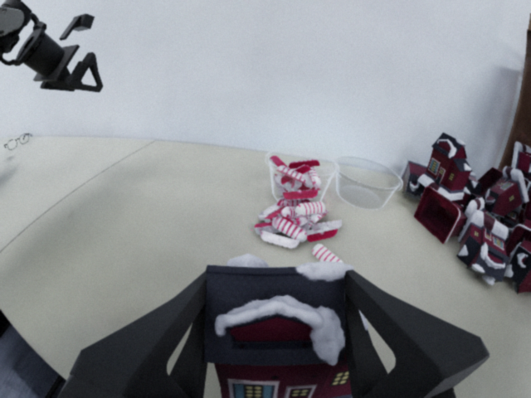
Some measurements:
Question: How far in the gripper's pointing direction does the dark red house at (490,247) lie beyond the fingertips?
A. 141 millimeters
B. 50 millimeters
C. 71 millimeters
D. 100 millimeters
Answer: D

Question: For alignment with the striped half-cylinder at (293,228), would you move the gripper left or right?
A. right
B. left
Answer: A

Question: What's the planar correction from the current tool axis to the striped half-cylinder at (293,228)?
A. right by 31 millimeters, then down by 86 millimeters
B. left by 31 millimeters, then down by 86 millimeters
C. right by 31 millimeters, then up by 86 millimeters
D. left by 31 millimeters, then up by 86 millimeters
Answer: A

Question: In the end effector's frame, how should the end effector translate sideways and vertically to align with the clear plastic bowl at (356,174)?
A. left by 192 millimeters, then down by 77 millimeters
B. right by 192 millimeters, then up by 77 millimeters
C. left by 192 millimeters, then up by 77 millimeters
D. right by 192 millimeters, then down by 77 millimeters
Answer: D

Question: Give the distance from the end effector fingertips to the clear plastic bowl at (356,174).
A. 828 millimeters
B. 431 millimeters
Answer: B

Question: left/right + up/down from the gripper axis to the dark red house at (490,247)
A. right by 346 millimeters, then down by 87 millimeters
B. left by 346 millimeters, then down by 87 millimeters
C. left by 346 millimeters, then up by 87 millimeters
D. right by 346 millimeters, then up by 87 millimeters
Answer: A

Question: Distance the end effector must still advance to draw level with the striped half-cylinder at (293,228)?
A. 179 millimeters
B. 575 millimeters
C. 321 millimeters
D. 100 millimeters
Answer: A

